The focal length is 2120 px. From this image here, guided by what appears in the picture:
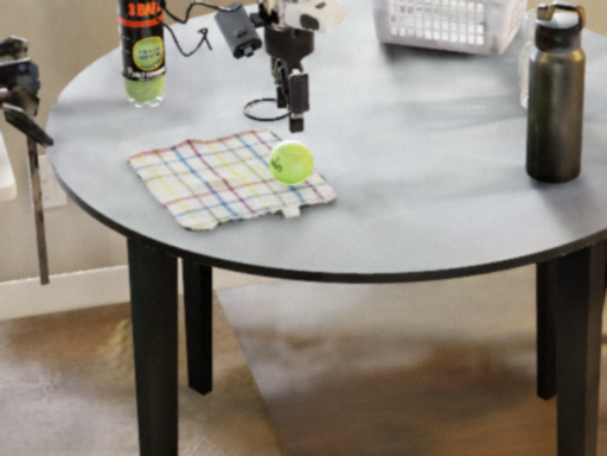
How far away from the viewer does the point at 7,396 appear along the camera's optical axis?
4173mm

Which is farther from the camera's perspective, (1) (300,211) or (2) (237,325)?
(2) (237,325)

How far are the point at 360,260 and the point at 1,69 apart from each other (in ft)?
2.252

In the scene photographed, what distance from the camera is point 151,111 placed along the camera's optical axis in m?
3.536

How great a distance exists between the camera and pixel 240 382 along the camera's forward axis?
419.9 cm

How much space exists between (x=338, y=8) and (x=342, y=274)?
0.399 metres

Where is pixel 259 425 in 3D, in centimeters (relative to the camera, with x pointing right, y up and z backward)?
(-8.5, -37.9, -406.3)

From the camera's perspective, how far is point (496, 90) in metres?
3.581

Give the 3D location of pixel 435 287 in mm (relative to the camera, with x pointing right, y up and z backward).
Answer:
(283, -128, -4525)

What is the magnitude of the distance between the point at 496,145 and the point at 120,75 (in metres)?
0.695

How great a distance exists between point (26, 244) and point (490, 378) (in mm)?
994

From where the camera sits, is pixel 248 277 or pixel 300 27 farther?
pixel 248 277

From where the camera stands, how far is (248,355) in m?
4.297

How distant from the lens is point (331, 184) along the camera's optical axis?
328.6 centimetres

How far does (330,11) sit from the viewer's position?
10.208 ft

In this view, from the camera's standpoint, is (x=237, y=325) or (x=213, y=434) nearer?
(x=213, y=434)

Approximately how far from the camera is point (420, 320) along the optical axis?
440.8 cm
